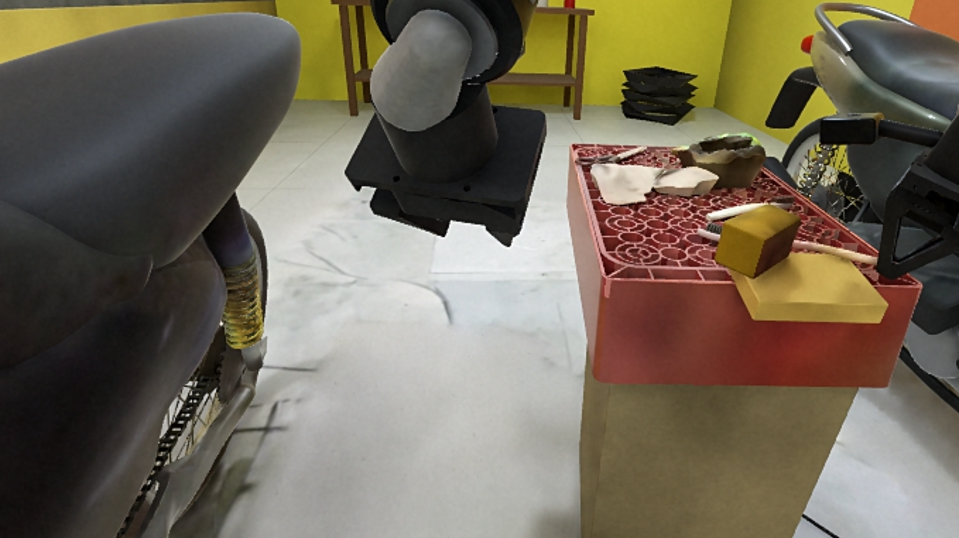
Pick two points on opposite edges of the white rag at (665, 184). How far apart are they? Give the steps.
Actual size ≈ 15.8 cm
Edge pixels: (594, 184), (714, 184)
Size in pixels = 714 − 594 = 120 px
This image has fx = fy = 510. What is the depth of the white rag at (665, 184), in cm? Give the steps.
Depth = focal length × actual size ÷ size in pixels = 510 × 15.8 ÷ 120 = 67.2 cm
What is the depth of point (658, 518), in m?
0.675
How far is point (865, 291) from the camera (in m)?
0.428
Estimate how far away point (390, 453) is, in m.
1.019
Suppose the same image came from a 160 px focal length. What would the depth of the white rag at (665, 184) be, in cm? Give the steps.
Depth = focal length × actual size ÷ size in pixels = 160 × 15.8 ÷ 120 = 21.1 cm
